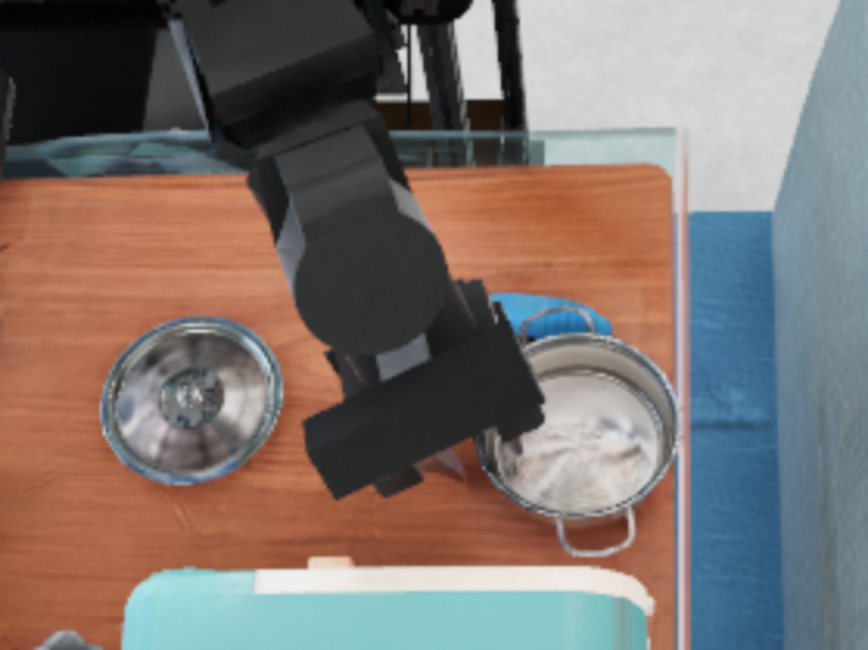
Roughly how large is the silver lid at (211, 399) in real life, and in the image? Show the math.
True span ≈ 9.8 cm
Opposite edges: (103, 399), (283, 399)
Apparent span = 283 − 103 = 180 px
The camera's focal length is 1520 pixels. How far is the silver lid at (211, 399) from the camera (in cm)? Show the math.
Depth = focal length × true span / apparent span = 1520 × 9.8 / 180 = 82.8 cm
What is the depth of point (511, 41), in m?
1.36
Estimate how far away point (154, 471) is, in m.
0.79
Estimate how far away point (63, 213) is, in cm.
86.9
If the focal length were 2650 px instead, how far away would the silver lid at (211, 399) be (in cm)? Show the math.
Depth = focal length × true span / apparent span = 2650 × 9.8 / 180 = 144.3 cm
